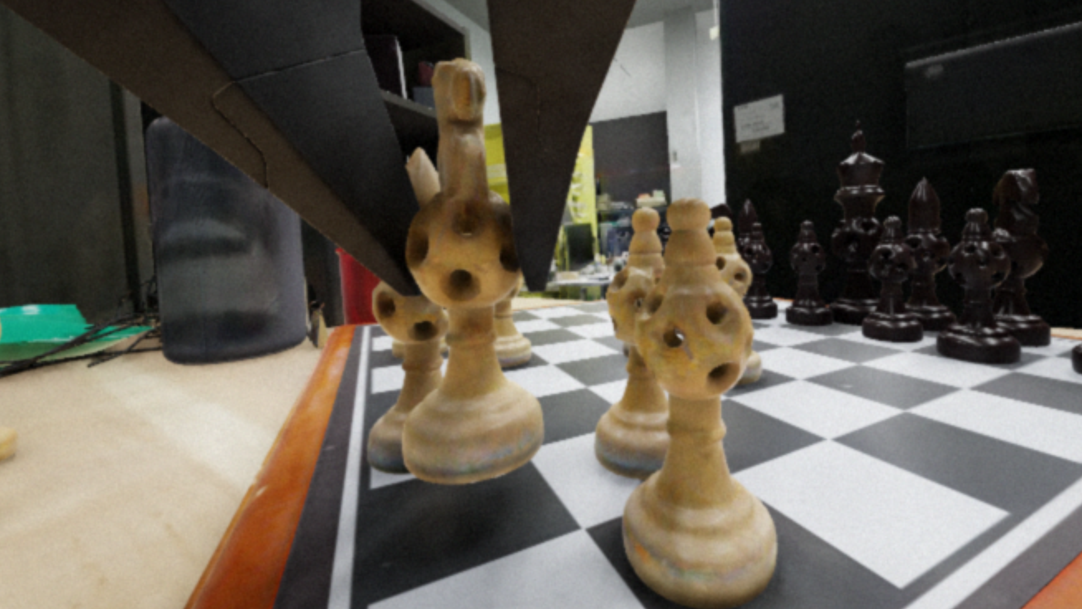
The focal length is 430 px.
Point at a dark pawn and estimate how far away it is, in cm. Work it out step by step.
Location: (970, 340)
Opposite edges: (979, 208), (979, 363)
Size in pixels = 363 − 208 = 155 px
Physical size ≈ 7.0 cm
Distance from the camera = focal length × physical size / size in pixels = 430 × 7.0 / 155 = 19.4 cm
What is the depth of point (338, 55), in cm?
7.9
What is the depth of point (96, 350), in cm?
35.9
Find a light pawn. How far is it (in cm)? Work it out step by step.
Location: (669, 535)
Opposite edges: (667, 241), (707, 608)
Size in pixels = √((707 − 667)² + (608 − 241)²) = 369 px
Physical size ≈ 6.0 cm
Distance from the camera = focal length × physical size / size in pixels = 430 × 6.0 / 369 = 7.0 cm
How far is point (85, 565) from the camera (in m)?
0.11
